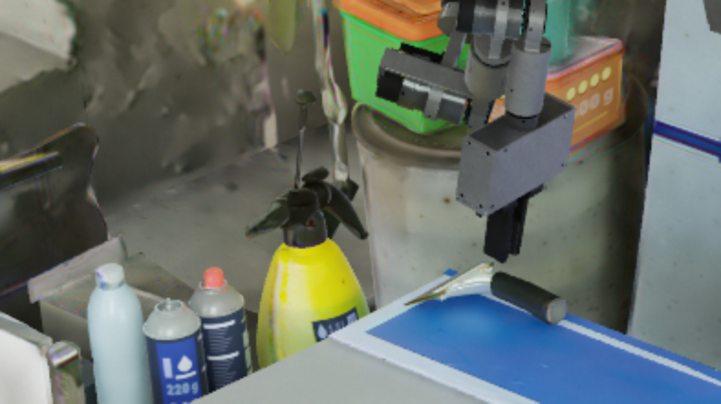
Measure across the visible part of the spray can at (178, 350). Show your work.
Real size ~ 6.4 cm
Opposite edges: (146, 354), (202, 348)
Apparent size = sqrt((202 - 146)**2 + (354 - 348)**2) = 56 px
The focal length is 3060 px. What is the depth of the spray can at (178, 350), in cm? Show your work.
Distance = focal length * real size / apparent size = 3060 * 6.4 / 56 = 349.7 cm
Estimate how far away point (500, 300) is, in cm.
346.8
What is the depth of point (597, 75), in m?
4.571
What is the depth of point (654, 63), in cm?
492.5
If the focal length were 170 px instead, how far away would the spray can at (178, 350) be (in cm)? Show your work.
Distance = focal length * real size / apparent size = 170 * 6.4 / 56 = 19.4 cm
